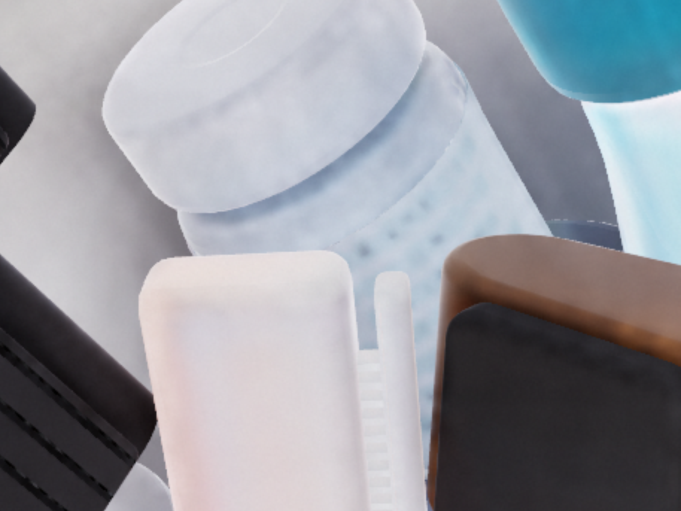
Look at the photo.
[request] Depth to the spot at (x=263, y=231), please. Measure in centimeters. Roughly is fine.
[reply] 21cm
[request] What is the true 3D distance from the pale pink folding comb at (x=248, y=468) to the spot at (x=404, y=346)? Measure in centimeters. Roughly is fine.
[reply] 2cm
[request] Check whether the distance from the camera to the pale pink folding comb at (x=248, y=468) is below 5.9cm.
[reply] nope
